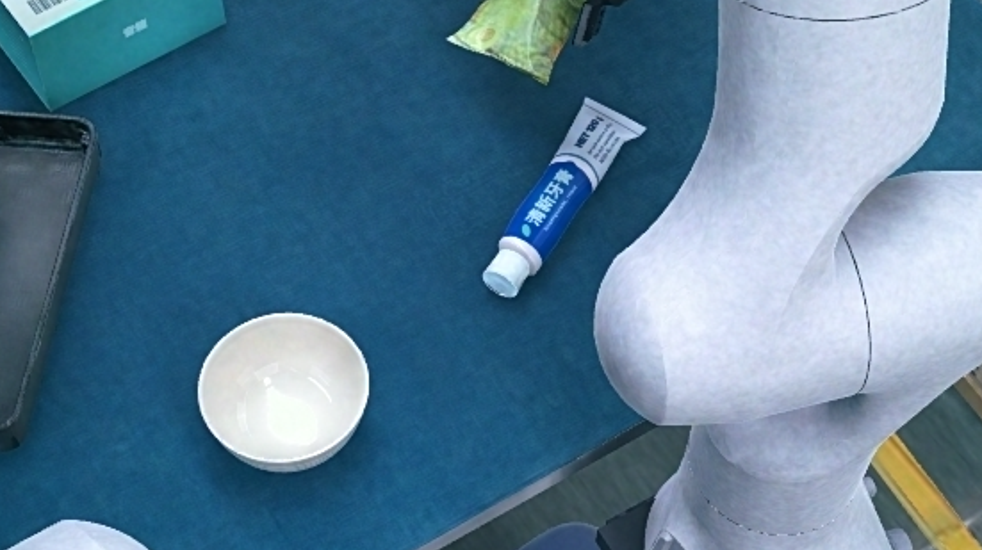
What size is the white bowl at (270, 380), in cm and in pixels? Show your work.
Real span ≈ 11.9 cm
Edges: (197, 392), (368, 392)
Apparent span = 368 - 197 = 171 px
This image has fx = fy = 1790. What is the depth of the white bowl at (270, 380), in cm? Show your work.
Distance = focal length · real span / apparent span = 1790 · 11.9 / 171 = 124.6 cm
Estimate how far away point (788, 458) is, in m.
1.031
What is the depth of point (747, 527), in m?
1.102
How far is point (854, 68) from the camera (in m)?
0.825
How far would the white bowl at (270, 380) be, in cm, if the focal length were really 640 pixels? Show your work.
Distance = focal length · real span / apparent span = 640 · 11.9 / 171 = 44.5 cm
